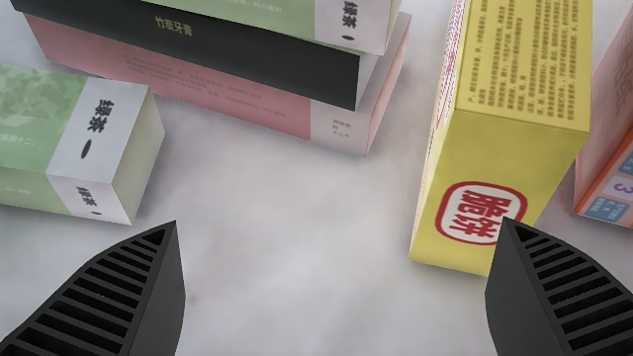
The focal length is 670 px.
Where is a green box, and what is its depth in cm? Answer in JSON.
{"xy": [87, 134], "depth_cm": 29.3}
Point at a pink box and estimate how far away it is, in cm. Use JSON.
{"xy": [356, 131], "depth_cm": 31.7}
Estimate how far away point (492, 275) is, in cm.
14.8
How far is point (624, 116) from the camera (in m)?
0.267
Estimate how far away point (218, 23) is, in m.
0.286
